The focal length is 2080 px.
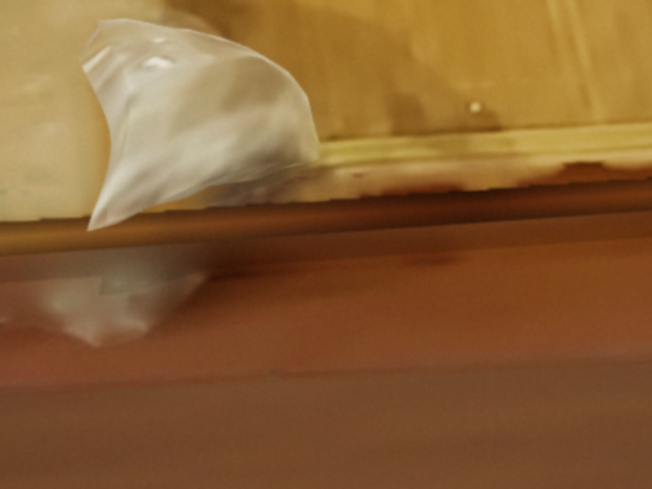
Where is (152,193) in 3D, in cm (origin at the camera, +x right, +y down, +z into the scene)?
(-5.6, -1.7, 67.6)

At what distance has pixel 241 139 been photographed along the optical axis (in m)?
0.68

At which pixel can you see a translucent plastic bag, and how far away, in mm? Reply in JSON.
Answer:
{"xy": [238, 119], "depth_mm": 684}

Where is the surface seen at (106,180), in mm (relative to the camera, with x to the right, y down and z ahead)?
(-72, -21, 684)

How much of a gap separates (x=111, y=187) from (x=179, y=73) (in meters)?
0.05

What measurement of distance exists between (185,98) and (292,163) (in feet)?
0.14

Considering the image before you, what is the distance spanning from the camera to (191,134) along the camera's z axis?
0.68 metres

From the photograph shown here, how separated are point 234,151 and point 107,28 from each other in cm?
7.5

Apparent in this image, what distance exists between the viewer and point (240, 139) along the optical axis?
682mm

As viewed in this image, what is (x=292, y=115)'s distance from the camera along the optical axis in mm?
691

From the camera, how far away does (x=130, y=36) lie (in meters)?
0.71

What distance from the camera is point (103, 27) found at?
722 millimetres

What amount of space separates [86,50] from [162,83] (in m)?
0.04

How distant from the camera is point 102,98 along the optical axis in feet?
2.31

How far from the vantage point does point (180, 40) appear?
0.71 meters
